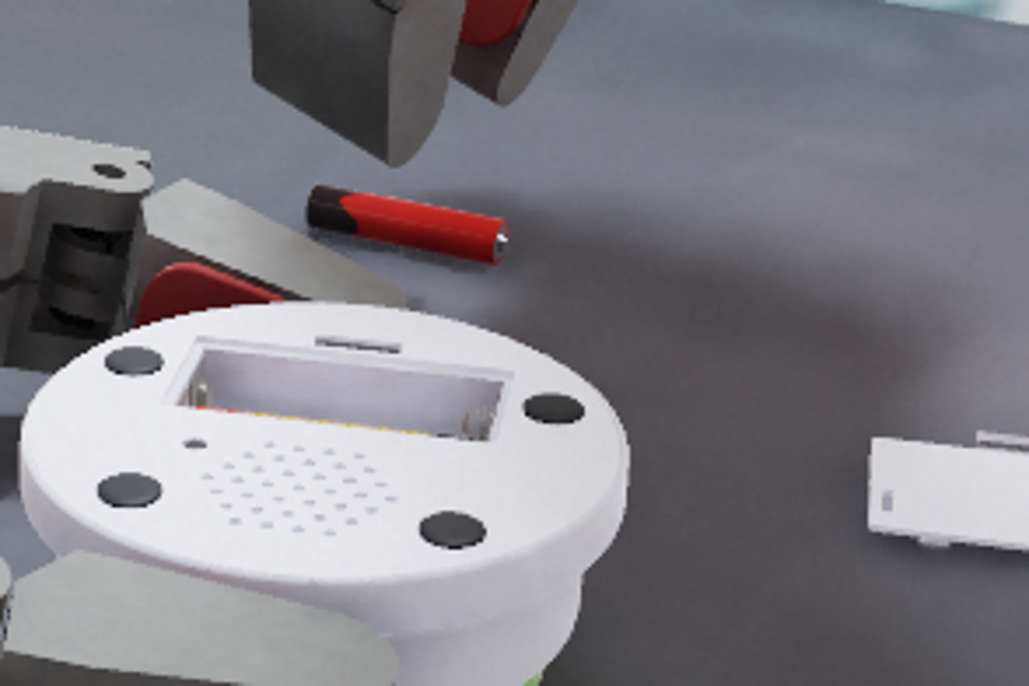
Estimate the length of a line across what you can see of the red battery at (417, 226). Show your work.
Actual size ≈ 4.4 cm
Edges: (308, 204), (506, 244)
Apparent size = √((506 - 308)² + (244 - 204)²) = 202 px
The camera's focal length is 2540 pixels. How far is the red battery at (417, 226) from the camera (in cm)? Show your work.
Distance from the camera = focal length · actual size / apparent size = 2540 · 4.4 / 202 = 55.3 cm
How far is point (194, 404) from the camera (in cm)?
39.5
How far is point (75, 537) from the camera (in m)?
0.349
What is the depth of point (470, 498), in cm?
35.5
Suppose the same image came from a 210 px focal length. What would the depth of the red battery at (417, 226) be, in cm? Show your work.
Distance from the camera = focal length · actual size / apparent size = 210 · 4.4 / 202 = 4.6 cm
